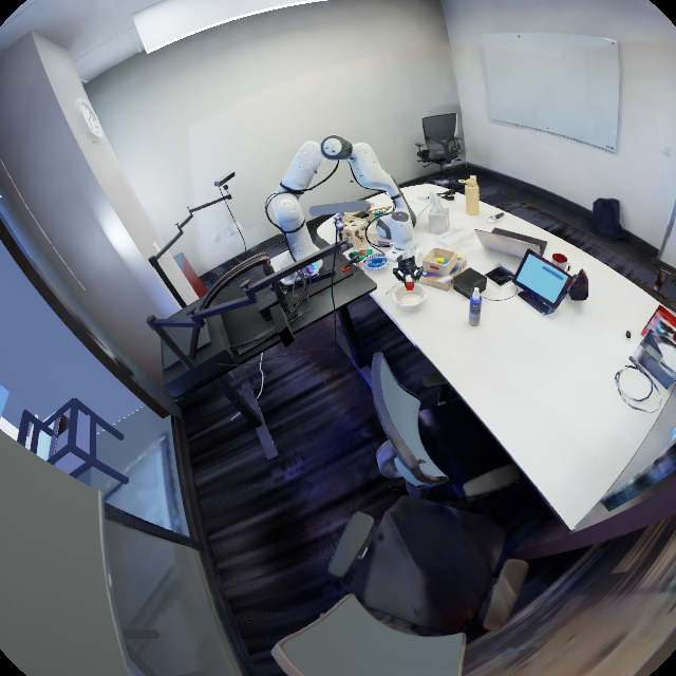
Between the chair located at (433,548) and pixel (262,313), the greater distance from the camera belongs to pixel (262,313).
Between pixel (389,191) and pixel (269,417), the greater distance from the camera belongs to pixel (269,417).
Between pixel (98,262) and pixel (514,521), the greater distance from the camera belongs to pixel (98,262).
